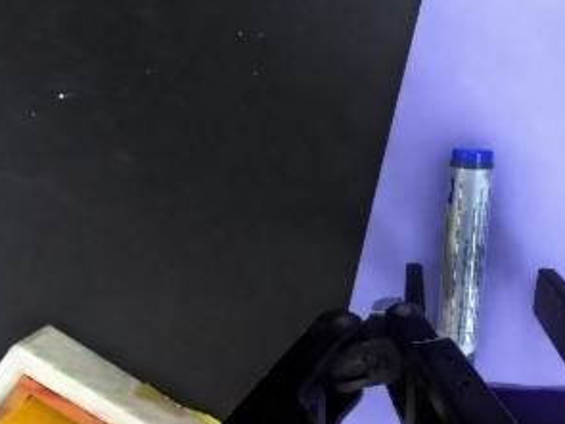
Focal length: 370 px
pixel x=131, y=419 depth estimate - 208mm
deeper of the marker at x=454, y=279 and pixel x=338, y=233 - Pixel x=338, y=233
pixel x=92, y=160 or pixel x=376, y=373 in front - Pixel x=376, y=373
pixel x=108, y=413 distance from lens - 210mm
